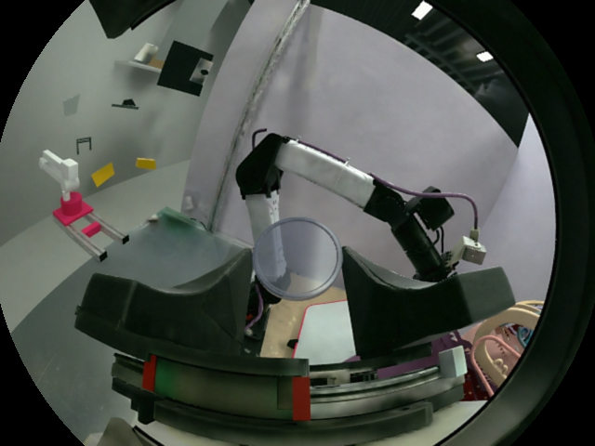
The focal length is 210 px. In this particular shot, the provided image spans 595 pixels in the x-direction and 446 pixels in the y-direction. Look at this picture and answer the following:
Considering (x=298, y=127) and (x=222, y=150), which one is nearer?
(x=298, y=127)

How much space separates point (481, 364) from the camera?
134 mm

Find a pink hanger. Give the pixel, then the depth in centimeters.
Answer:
(476, 344), 12.7 centimeters

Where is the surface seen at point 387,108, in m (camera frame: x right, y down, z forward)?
(0.287, -0.368, 0.570)

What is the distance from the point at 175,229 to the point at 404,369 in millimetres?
771

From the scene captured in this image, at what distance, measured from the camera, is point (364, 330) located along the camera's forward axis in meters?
0.10

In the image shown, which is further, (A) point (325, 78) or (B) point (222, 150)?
(B) point (222, 150)

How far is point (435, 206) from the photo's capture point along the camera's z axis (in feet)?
1.03

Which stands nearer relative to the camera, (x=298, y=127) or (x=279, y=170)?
(x=279, y=170)

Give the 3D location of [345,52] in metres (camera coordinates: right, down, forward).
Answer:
(0.151, -0.539, 0.507)

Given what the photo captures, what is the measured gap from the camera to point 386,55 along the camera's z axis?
494mm

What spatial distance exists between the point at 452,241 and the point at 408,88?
62.5 centimetres

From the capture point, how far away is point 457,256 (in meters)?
0.28

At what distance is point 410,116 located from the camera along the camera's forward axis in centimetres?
57.0

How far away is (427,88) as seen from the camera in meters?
0.52

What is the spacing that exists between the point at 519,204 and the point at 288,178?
0.93 m

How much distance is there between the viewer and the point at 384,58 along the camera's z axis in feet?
1.64

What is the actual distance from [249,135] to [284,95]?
0.17 m
